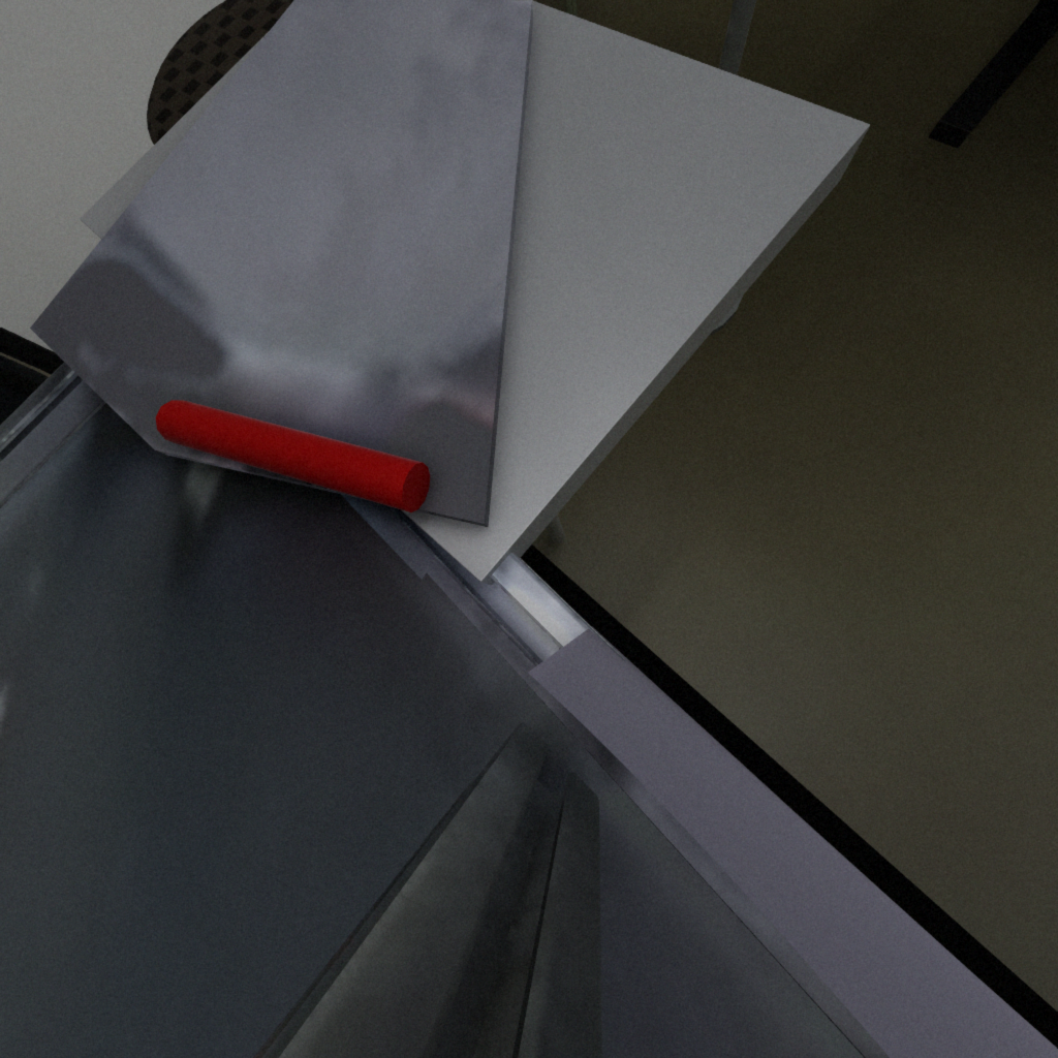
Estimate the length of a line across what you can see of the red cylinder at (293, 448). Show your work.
True size ~ 1.6 cm
Opposite edges: (285, 476), (299, 429)
Size in pixels = sqrt((299 - 285)**2 + (476 - 429)**2) = 49 px
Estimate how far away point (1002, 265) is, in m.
0.870
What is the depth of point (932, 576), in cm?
76.5
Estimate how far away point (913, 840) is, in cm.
68.6
